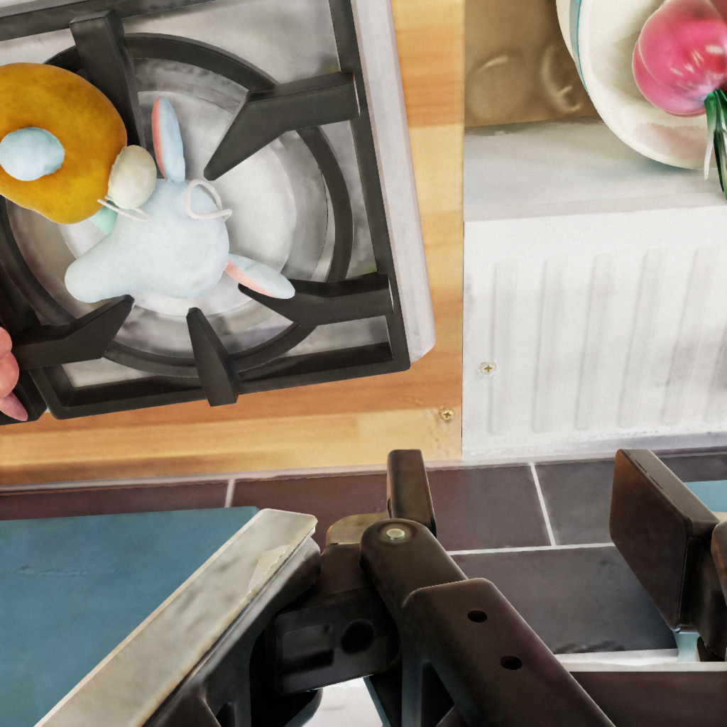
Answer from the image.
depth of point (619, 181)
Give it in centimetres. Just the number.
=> 29.5
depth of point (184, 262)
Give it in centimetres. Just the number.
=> 21.7
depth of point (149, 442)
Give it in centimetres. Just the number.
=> 33.0
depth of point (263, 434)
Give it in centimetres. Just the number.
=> 32.8
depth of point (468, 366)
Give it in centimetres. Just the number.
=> 30.6
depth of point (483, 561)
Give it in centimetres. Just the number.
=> 29.2
